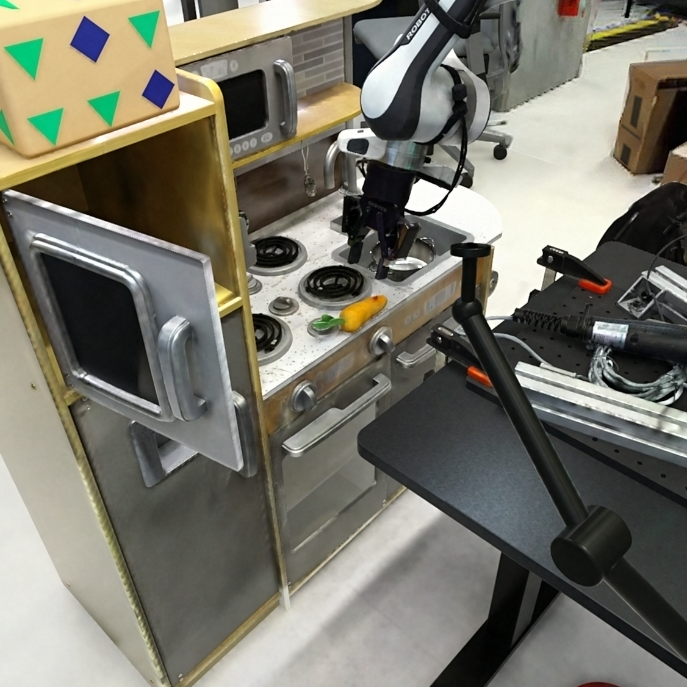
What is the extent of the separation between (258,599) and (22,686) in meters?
0.46

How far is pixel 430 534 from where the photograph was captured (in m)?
1.51

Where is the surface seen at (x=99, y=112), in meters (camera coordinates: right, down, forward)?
(-0.236, -0.224, 0.675)

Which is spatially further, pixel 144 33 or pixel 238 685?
pixel 238 685

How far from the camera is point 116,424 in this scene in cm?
85.3

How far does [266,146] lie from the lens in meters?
1.15

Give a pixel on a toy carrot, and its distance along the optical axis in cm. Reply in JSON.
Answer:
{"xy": [356, 315], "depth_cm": 113.0}

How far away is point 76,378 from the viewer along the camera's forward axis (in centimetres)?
73.0

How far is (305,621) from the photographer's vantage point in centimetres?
136.2

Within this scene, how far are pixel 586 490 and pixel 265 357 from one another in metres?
0.55

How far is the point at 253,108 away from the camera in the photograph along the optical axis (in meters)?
1.10

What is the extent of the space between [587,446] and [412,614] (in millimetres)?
765

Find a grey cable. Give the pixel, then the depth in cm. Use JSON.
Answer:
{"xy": [594, 376], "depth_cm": 79.4}

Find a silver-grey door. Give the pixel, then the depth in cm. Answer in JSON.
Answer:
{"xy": [147, 334], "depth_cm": 61.1}

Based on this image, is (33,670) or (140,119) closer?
(140,119)

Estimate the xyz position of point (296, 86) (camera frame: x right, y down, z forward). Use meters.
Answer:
(-0.088, -0.487, 1.319)

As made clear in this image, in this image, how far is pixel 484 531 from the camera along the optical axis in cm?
68.0

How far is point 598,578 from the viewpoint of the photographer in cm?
41.5

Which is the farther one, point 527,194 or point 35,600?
point 527,194

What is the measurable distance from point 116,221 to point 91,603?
71.4 cm
